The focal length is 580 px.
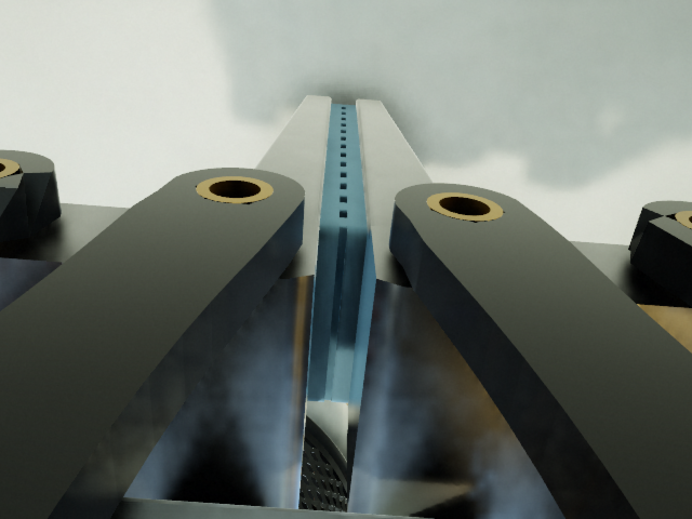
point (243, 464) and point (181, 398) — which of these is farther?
point (243, 464)

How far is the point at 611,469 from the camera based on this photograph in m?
0.022

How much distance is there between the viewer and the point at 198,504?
24 mm

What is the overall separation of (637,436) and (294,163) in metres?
0.053

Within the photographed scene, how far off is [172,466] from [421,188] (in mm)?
33

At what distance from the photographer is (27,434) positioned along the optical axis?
0.068 ft

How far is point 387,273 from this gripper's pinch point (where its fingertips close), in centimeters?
7.1

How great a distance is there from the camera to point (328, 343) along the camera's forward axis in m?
0.062

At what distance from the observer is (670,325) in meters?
0.044

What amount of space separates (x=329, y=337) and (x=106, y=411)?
0.040 meters

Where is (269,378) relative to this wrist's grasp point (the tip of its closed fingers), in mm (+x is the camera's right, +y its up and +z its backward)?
(-5, -29, 66)

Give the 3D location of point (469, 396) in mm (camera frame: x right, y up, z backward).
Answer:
(10, -11, -47)

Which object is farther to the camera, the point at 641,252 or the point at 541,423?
the point at 641,252

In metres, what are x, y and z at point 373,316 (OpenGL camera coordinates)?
(0.002, -0.004, -0.045)

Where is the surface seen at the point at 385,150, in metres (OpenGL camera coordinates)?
(0.005, 0.015, -0.079)

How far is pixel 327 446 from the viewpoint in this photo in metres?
0.149

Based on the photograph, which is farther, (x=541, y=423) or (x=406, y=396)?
(x=406, y=396)

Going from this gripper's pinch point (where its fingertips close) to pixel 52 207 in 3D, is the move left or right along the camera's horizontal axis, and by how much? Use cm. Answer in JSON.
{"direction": "left", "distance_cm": 2.2}

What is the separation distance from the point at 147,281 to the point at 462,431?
3.0cm

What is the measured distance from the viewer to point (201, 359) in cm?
3.0

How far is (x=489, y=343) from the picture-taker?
31 mm

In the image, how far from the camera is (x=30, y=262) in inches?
1.64
